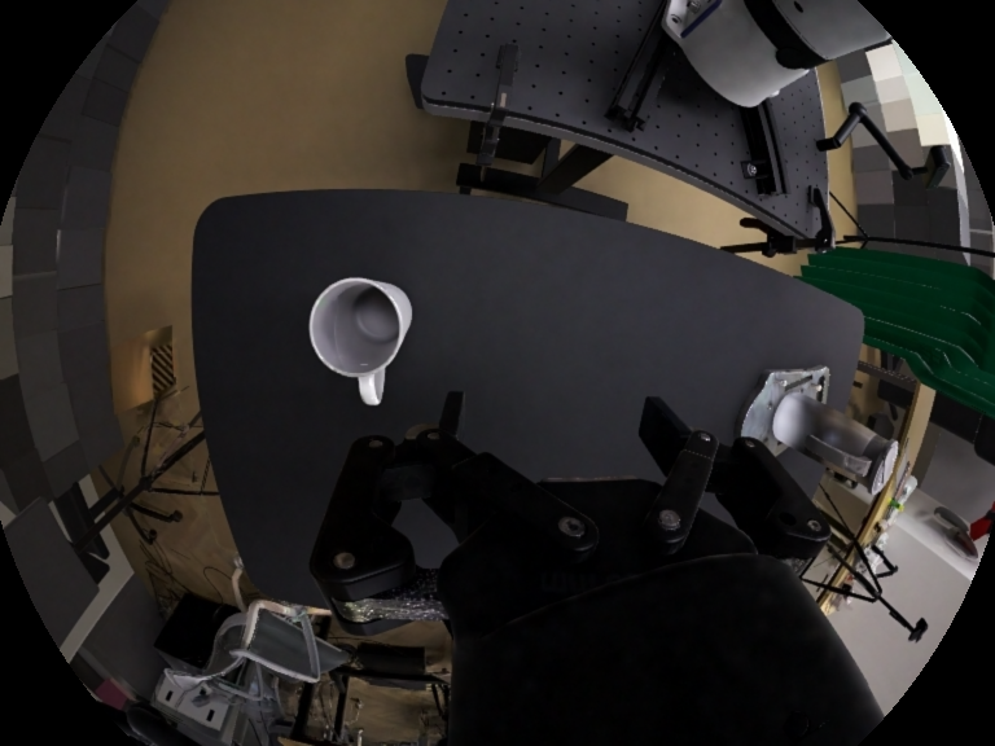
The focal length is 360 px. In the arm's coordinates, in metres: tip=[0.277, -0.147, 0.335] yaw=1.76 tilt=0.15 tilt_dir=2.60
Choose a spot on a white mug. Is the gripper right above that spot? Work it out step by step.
White mug: at (353, 325)
Where the gripper would land: (493, 326)
Gap right in the image ≈ -0.163 m
Gap up in the image ≈ 0.004 m
Image right, in the arm's axes = (cos(yaw), sin(yaw)) = (cos(1.76), sin(1.76)) = (-0.188, 0.982)
Image up, in the arm's axes = (-sin(yaw), cos(yaw)) = (-0.982, -0.188)
Move = gap right * image right + gap up * image up = -0.163 * (-0.188, 0.982) + 0.004 * (-0.982, -0.188) = (0.027, -0.161) m
Goal = tip + move = (0.277, -0.147) + (0.027, -0.161) = (0.304, -0.308) m
Distance to move = sqrt(0.027^2 + (-0.161)^2) = 0.163 m
Lined up (within 0.02 m)? 0.163 >= 0.02, so no
